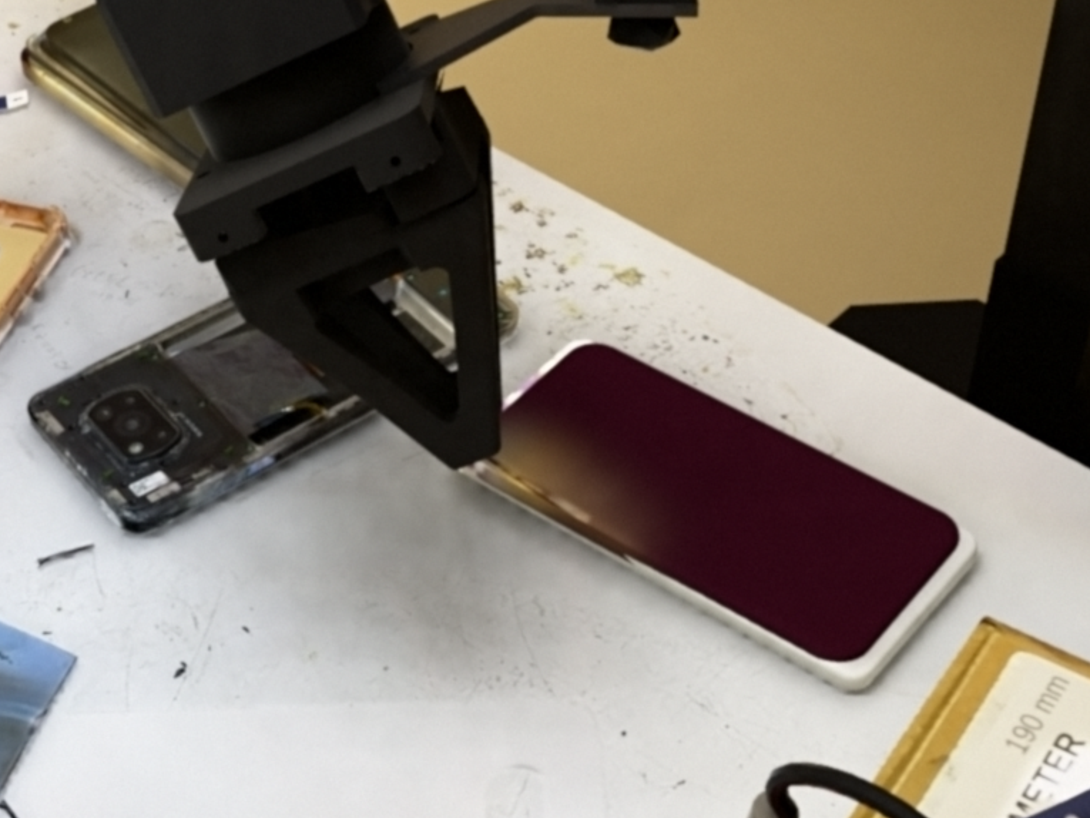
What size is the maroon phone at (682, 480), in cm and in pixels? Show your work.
Actual span ≈ 15.3 cm
Edges: (518, 387), (924, 618)
Apparent span = √((924 - 518)² + (618 - 387)²) = 467 px
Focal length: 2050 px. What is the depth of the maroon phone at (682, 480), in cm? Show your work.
Depth = focal length · actual span / apparent span = 2050 · 15.3 / 467 = 67.2 cm
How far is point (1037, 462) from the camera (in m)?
0.665
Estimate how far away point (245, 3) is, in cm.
47.4
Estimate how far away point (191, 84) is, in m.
0.483
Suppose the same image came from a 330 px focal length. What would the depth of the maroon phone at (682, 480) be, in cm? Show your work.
Depth = focal length · actual span / apparent span = 330 · 15.3 / 467 = 10.8 cm
